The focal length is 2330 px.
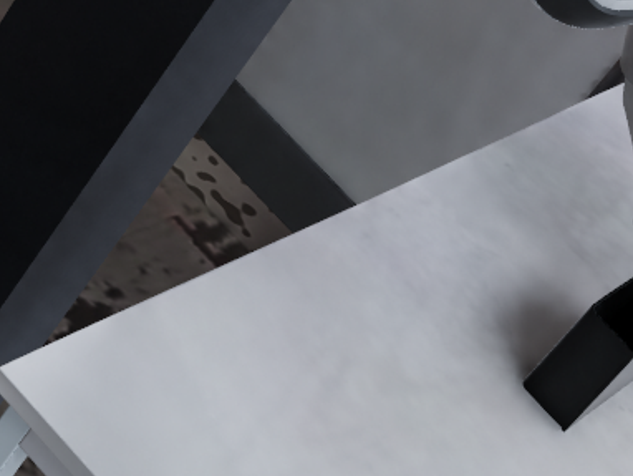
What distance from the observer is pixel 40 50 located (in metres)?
1.873

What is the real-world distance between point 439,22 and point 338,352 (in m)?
1.077

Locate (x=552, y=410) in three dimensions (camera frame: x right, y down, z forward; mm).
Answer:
(143, 105, 1411)

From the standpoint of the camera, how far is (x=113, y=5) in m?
1.822

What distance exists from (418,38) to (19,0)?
2.052ft

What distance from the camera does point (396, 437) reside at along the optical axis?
1319 millimetres

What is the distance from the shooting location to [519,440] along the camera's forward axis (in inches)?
54.38

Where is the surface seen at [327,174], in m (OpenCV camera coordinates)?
(0.012, -0.067, 2.499)

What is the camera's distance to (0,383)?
118.5cm

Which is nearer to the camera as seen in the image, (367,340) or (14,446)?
(14,446)

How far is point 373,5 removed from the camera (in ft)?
7.920

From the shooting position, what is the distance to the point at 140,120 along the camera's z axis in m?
1.858

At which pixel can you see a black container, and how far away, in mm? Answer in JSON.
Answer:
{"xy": [628, 324], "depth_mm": 1505}

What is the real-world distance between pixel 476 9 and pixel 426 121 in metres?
0.137

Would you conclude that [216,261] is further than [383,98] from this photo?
Yes

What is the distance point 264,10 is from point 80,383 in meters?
0.719

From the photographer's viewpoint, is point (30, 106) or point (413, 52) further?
point (413, 52)

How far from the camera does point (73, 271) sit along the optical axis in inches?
80.24
